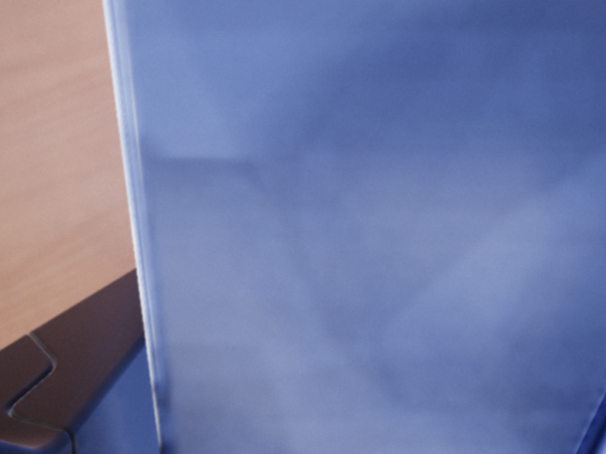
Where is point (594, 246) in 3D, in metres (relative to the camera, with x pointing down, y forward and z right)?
(0.001, 0.053, 0.019)

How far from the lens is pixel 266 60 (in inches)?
1.71

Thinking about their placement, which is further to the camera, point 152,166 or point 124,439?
point 124,439

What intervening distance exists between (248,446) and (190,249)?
0.022 metres

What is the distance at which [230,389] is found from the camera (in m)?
0.062

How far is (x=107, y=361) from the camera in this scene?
0.068 meters

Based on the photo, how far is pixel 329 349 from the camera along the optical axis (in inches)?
2.34

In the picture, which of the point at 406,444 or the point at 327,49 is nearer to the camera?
the point at 327,49

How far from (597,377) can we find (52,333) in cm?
4.6

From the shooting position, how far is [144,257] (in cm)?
5.3

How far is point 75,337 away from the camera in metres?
0.073

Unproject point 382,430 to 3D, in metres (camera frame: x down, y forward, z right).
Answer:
(0.016, 0.066, 0.006)

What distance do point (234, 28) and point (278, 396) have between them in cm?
3.1

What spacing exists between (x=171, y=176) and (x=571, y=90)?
0.075 ft

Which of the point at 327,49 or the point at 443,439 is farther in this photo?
the point at 443,439

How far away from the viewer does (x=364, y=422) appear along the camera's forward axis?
66 millimetres

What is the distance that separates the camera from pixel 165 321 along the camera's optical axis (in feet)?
0.186

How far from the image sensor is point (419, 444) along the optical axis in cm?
6.8

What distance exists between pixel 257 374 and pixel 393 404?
0.011 meters

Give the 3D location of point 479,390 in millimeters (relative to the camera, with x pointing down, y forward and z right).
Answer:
(13, 63, 14)
